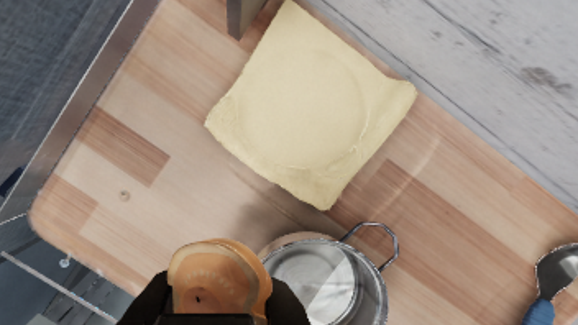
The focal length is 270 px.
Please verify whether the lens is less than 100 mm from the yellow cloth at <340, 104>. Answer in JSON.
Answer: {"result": false}
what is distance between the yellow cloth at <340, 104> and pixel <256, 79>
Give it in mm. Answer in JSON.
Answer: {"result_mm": 59}
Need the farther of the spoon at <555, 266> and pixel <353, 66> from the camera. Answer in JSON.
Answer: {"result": "spoon at <555, 266>"}
